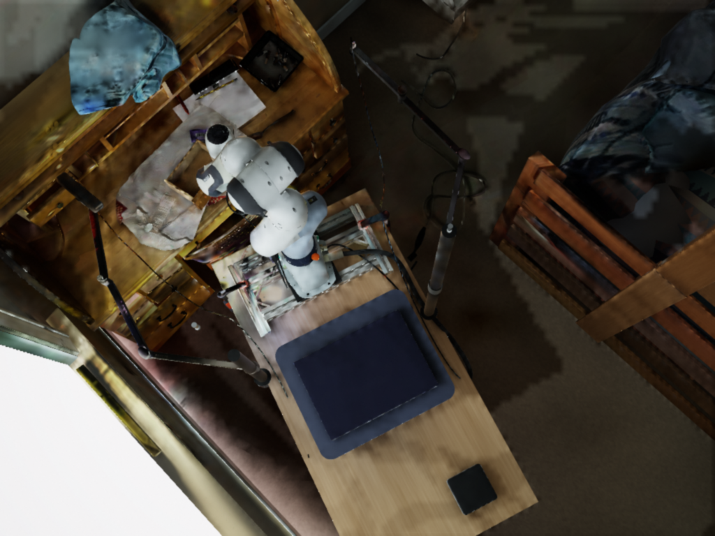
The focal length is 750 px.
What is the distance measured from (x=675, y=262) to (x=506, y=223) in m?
0.96

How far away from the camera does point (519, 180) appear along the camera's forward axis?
2.68 meters

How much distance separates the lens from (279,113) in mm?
2771

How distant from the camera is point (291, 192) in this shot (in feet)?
6.46

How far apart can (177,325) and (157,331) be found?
9.7 cm

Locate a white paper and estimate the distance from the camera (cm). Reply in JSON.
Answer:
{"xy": [239, 107], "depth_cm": 278.1}

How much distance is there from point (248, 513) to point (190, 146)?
133.9 centimetres

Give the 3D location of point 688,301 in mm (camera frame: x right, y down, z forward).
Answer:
(1036, 106, 2355)

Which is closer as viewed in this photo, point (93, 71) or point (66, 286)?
point (93, 71)

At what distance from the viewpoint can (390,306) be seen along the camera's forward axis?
235.1 cm

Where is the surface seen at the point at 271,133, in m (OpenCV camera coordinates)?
(-0.315, -0.491, 2.752)

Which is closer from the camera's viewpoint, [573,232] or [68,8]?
[68,8]

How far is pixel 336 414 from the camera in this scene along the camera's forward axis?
223.8 cm

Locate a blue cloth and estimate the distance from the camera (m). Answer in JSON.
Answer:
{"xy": [115, 70], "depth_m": 2.286}

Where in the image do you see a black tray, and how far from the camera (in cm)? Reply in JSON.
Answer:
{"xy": [269, 71], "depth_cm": 279.3}

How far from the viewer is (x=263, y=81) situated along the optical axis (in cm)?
279.0

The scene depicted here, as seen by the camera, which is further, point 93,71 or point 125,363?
point 125,363

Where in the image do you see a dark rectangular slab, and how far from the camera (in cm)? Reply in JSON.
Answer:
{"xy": [386, 371], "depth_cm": 226.4}

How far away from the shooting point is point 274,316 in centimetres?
254.9

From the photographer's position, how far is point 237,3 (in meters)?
2.46

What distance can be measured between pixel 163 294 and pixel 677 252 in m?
1.84
